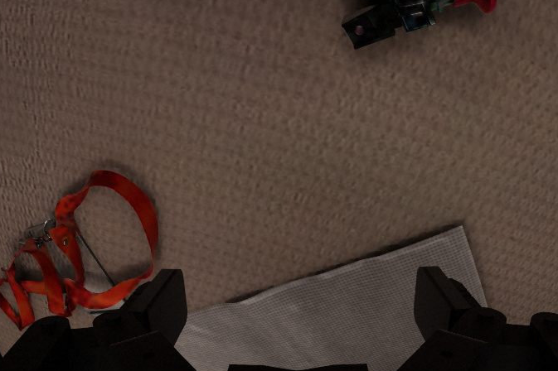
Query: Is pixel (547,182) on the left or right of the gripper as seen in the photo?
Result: right
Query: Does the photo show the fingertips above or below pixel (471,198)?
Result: below
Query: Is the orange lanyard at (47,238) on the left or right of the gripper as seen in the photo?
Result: left
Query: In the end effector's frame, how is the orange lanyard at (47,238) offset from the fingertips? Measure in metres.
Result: 0.199 m left, then 0.026 m down, then 0.128 m forward
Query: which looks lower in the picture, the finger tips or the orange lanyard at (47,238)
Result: the finger tips
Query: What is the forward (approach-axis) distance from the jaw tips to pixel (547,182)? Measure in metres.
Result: 0.089 m
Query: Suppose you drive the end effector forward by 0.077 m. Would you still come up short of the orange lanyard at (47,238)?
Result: yes
